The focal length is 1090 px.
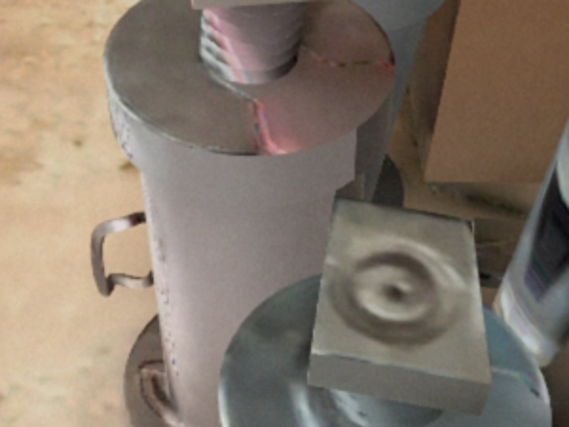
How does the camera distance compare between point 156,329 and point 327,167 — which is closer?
point 327,167

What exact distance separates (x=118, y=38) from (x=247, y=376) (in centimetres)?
18.6

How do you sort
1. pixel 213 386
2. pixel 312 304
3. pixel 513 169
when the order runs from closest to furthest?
pixel 312 304
pixel 213 386
pixel 513 169

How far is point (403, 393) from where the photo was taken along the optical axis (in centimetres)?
32.8

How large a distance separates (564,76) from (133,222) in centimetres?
31.2

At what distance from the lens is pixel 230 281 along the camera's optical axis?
502 millimetres

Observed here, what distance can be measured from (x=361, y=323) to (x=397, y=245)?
0.114 feet

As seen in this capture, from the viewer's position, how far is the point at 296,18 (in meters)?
0.449

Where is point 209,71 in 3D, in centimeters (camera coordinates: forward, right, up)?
(47.2, -3.3, 6.2)

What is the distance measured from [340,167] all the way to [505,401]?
0.131 meters

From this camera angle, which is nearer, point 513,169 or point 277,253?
point 277,253

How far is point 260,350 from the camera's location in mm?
380

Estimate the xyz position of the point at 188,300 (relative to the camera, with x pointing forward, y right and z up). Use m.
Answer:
(0.523, -0.046, -0.042)

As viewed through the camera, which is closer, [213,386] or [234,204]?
[234,204]

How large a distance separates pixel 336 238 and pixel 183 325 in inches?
8.05

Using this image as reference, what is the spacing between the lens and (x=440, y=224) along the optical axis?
1.182ft

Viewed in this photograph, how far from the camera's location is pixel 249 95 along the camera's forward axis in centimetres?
46.2

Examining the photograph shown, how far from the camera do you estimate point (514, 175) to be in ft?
2.530

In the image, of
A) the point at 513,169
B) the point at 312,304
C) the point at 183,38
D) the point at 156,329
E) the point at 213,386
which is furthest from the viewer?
the point at 513,169

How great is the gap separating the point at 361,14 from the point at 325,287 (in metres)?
0.203

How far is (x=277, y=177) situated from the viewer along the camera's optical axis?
0.446m

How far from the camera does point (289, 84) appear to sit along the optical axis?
18.45 inches

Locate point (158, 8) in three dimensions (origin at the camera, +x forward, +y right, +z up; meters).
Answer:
(0.502, -0.058, 0.094)
